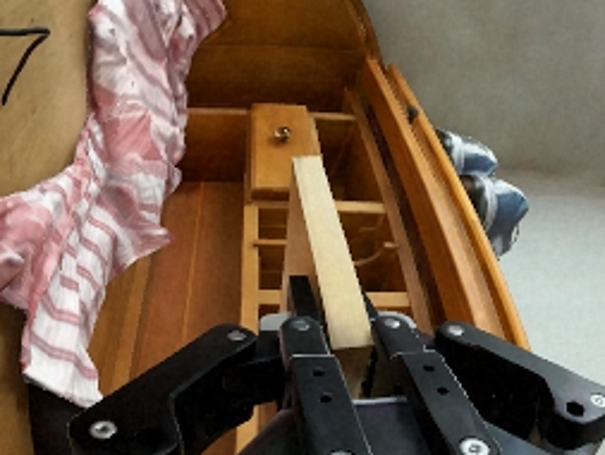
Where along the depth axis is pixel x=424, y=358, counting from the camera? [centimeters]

10.3 centimeters.

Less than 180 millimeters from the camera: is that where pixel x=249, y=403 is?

Yes.

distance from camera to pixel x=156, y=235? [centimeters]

42.0 centimeters.

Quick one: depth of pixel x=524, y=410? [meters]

0.111 meters.

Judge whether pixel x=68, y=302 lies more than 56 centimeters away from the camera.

No.

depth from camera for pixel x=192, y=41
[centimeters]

61.7 centimeters.

